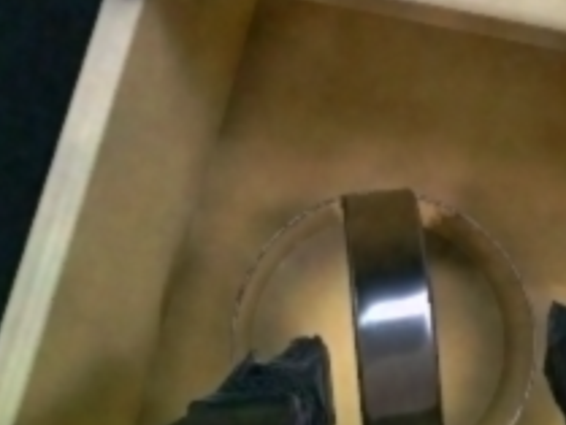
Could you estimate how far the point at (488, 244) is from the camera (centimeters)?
19.3

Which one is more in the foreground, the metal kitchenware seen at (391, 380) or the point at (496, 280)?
metal kitchenware seen at (391, 380)

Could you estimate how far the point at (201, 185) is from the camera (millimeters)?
226

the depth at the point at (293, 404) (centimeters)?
11.9

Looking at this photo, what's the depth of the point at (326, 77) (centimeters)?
23.0

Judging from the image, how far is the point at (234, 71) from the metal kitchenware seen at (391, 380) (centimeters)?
10.3

